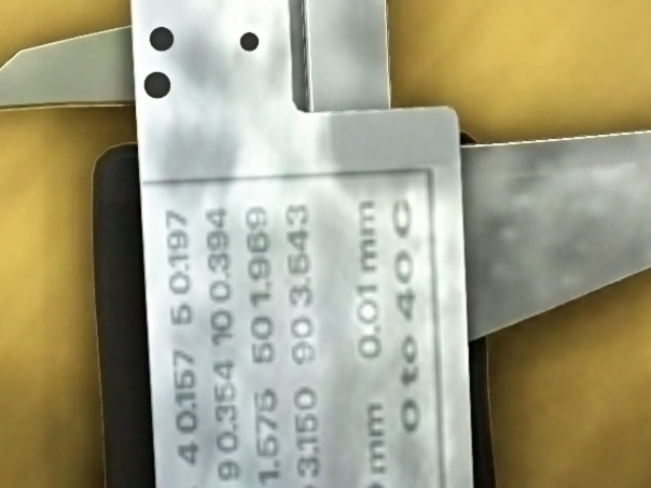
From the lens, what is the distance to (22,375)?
0.363 ft

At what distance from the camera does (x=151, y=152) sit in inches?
3.76

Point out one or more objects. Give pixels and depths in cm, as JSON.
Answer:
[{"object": "silver caliper", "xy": [349, 445], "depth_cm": 9.7}]

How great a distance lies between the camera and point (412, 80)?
109mm

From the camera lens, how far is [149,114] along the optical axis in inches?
3.76

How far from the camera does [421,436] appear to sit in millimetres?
97

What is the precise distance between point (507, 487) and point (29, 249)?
0.046 meters

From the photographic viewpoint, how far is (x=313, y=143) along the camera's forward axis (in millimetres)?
96

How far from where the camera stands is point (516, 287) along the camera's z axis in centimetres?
9.9

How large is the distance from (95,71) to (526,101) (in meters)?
0.036

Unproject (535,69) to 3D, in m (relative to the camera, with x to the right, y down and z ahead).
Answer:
(0.018, -0.015, 0.109)

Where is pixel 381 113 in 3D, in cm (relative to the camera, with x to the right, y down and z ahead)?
(0.4, -1.0, 9.6)

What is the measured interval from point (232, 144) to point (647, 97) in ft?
0.121

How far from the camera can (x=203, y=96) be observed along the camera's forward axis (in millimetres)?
95
